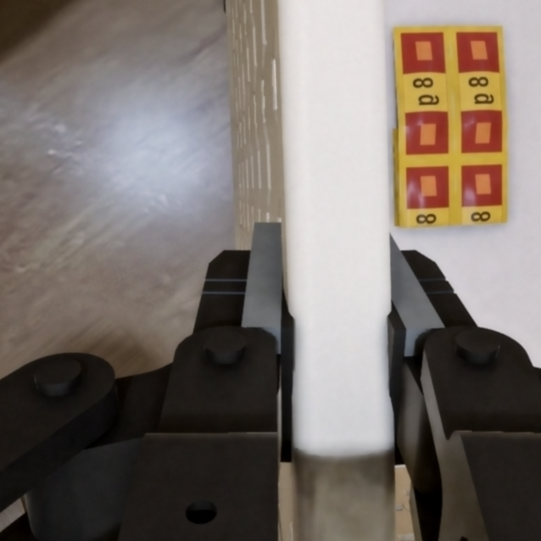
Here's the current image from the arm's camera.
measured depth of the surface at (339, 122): 0.09 metres
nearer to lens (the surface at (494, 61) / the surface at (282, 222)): the surface at (282, 222)
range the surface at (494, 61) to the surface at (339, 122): 0.47 metres
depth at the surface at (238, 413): 0.08 metres
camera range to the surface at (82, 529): 0.08 metres
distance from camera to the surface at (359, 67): 0.09 metres
